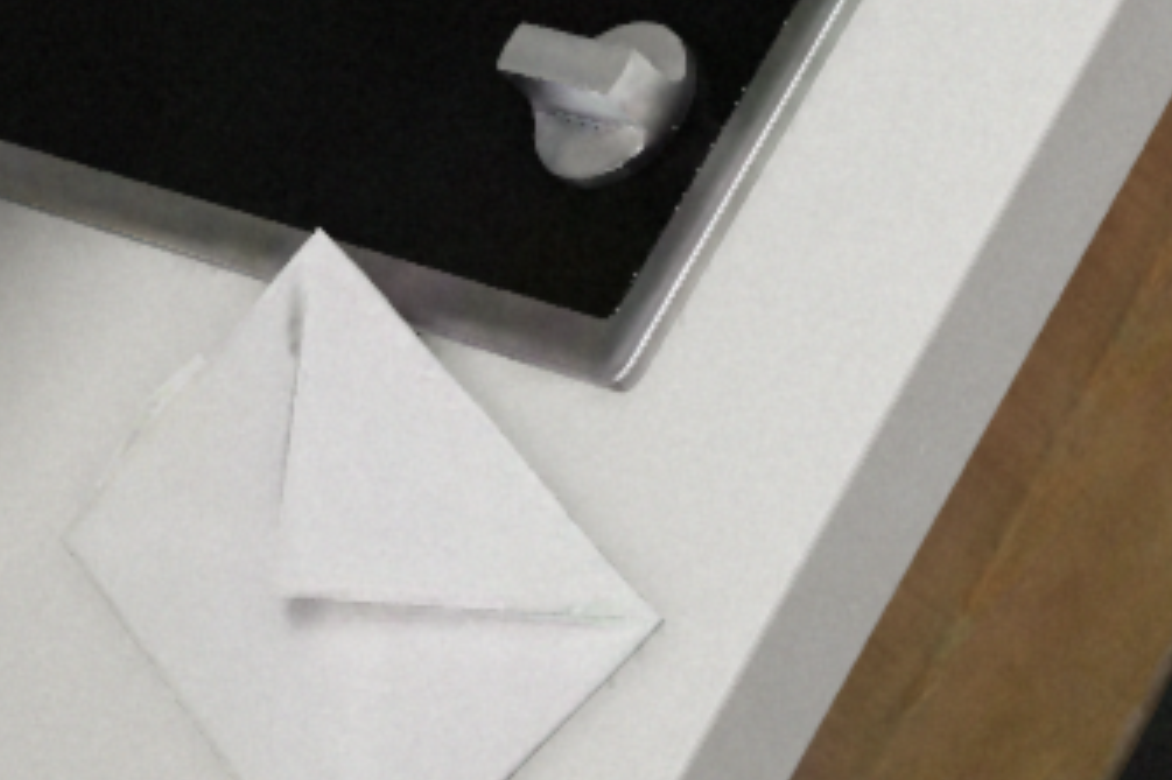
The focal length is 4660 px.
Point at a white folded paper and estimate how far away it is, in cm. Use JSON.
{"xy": [351, 526], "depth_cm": 99.4}
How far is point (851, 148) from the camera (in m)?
0.983
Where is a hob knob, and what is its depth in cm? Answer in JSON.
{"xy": [568, 89], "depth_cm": 100.5}
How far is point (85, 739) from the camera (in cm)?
102.1
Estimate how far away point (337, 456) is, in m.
1.008
